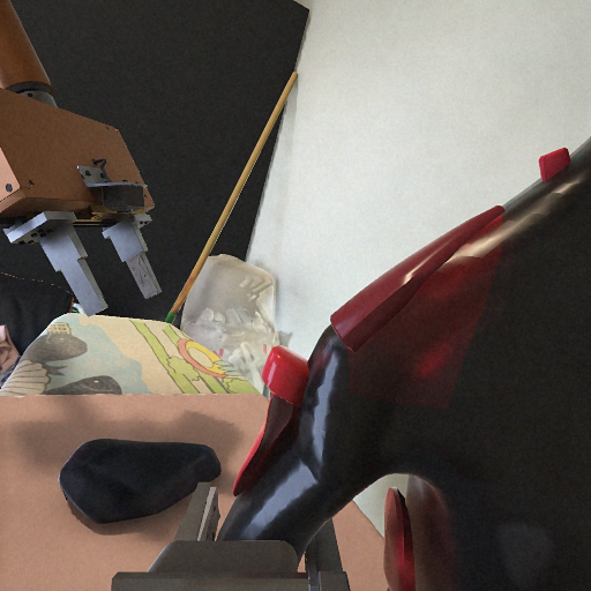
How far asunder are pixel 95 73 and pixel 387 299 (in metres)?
1.560

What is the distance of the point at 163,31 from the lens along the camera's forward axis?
4.583 feet

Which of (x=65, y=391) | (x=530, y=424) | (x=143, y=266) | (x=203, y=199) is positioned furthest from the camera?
(x=203, y=199)

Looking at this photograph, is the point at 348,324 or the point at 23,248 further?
the point at 23,248

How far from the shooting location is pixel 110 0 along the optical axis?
130.3cm

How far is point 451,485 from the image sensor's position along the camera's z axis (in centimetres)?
10.2

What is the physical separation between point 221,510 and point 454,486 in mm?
323

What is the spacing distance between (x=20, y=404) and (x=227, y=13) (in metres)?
1.494

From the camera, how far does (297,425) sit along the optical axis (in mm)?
115

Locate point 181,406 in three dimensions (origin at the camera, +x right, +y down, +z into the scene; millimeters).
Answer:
(-136, 134, 516)

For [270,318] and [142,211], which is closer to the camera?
[142,211]

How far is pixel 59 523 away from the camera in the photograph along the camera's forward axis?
0.317 metres

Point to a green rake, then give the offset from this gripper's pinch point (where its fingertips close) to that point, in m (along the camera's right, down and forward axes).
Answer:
(289, 89), offset (-0.012, -0.844, 1.463)

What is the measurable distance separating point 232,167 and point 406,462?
5.449ft

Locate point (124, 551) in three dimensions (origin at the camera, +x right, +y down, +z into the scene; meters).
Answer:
(-0.123, 0.184, 0.310)

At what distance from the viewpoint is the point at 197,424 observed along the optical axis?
491 mm

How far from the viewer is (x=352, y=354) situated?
0.352ft

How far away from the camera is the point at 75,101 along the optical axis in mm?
1343

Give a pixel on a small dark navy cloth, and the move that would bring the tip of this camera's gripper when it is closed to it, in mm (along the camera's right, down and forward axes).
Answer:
(151,473), offset (-105, 72, 199)
